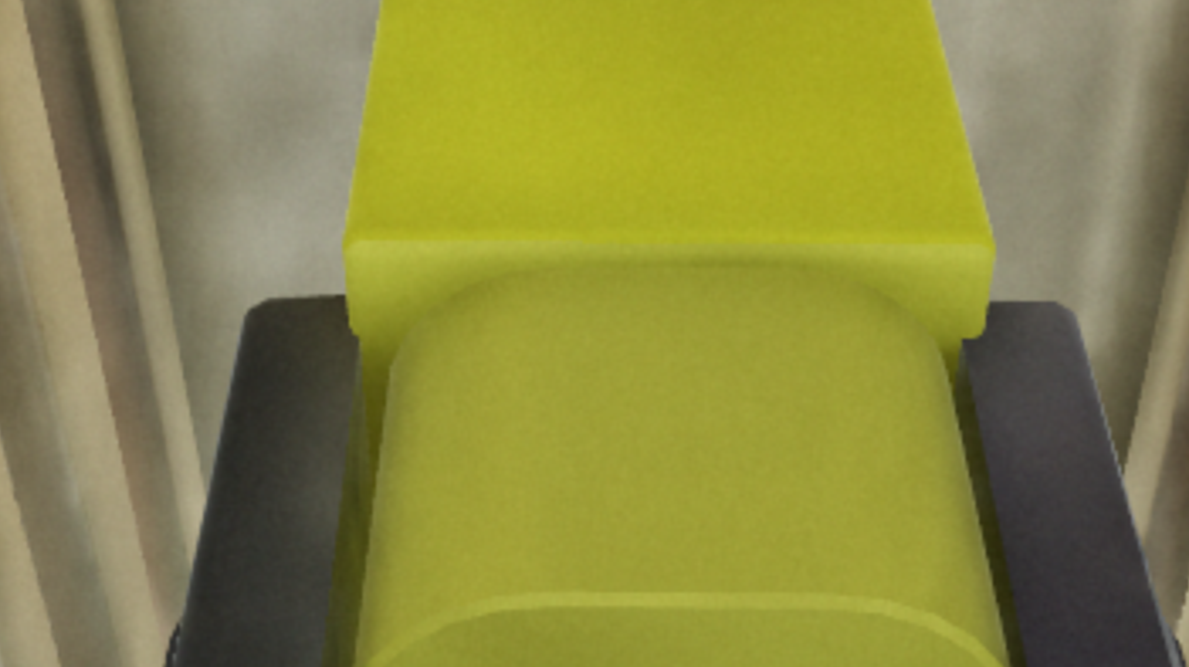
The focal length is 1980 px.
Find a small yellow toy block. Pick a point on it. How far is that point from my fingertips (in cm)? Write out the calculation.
Where the fingertips would meet: pixel (658, 441), depth ~ 10.6 cm
Small yellow toy block: pixel (635, 184), depth ~ 9.6 cm
Ahead = object depth - fingertip depth = 9.6 - 10.6 = -1.0 cm
Right of the fingertips ~ -0.2 cm
Down from the fingertips ~ -1.4 cm
Total distance = sqrt(ahead**2 + right**2 + down**2) = sqrt((-1.0)**2 + (-0.2)**2 + (-1.4)**2) = 1.7 cm
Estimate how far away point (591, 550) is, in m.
0.079
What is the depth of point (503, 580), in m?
0.078
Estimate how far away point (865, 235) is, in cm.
9.3
